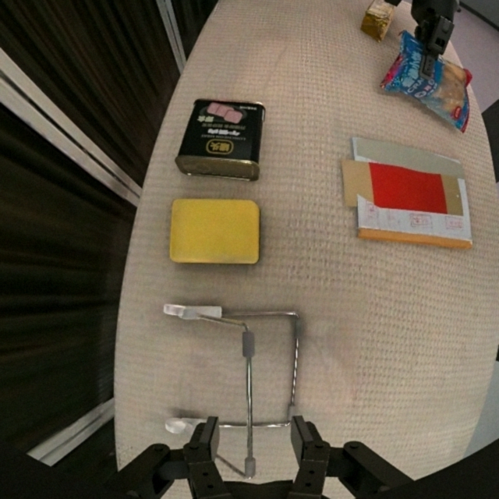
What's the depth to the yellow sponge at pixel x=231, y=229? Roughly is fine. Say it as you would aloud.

twenty-seven centimetres

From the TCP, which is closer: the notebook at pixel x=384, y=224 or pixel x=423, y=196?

the notebook

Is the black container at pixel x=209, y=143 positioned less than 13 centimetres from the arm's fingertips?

no

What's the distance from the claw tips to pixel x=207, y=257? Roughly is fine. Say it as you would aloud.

seventeen centimetres

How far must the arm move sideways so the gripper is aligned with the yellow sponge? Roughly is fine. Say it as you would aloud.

left: two centimetres

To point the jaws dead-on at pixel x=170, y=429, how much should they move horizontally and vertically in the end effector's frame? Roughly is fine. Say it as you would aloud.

left: nine centimetres and down: six centimetres

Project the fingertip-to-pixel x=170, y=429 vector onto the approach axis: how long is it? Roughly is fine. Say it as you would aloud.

nine centimetres

